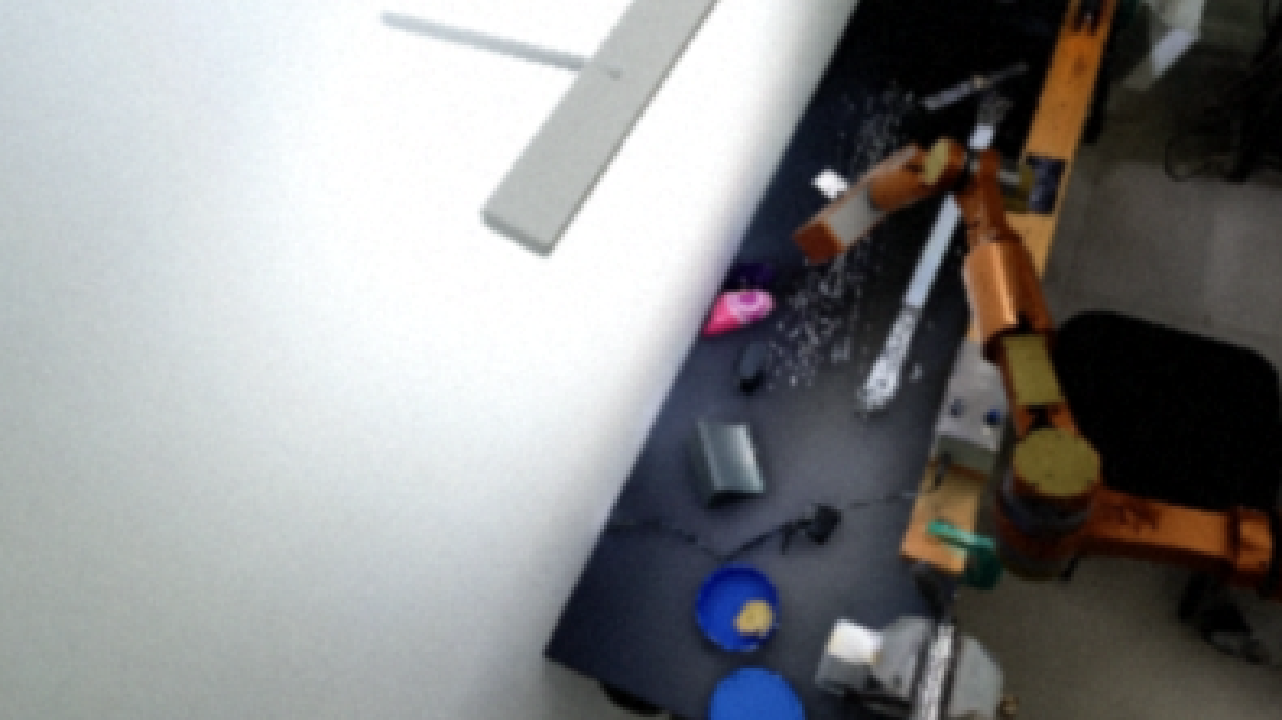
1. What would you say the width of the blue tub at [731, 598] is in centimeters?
about 9.3 cm
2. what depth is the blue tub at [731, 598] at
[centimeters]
about 92.0 cm
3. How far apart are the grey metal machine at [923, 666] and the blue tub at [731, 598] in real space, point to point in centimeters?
about 22.5 cm
